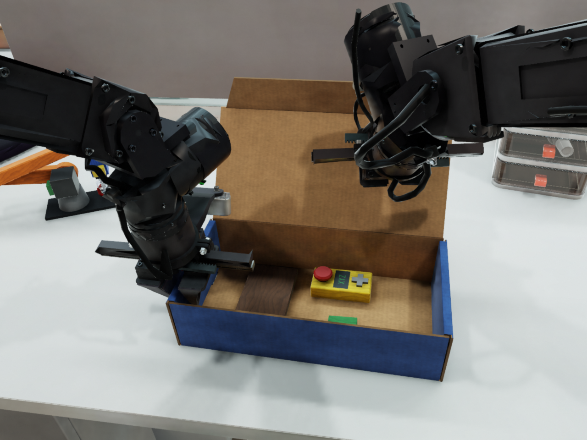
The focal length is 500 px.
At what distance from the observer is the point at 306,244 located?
62.7 cm

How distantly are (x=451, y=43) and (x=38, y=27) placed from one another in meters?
0.977

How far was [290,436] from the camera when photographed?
484 millimetres

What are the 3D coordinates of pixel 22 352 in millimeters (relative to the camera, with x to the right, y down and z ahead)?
(-308, 151, 570)

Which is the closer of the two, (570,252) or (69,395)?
(69,395)

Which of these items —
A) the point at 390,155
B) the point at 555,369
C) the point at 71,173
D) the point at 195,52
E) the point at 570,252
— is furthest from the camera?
the point at 195,52

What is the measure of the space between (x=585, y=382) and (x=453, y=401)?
5.45 inches

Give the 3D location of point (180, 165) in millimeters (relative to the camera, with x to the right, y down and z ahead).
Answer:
(-100, -49, 446)

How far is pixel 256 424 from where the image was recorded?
1.600 ft

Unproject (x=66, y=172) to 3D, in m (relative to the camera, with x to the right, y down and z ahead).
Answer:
(-0.340, -0.071, 0.748)

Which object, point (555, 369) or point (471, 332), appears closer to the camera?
point (555, 369)

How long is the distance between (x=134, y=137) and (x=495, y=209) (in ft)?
1.802

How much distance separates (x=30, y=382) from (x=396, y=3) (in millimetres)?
521

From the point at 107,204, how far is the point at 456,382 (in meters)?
0.566

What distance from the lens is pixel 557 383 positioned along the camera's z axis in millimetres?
509

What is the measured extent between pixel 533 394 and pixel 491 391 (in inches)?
1.60

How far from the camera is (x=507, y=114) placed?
28.6 centimetres

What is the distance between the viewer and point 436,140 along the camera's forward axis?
0.390m

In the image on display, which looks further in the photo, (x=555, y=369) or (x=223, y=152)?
(x=555, y=369)

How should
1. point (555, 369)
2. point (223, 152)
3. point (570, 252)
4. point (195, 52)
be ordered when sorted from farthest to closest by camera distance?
1. point (195, 52)
2. point (570, 252)
3. point (555, 369)
4. point (223, 152)

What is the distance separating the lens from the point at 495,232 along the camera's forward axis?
27.54 inches

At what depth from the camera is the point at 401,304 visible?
1.962ft

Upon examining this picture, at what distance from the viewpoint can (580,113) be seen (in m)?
0.232
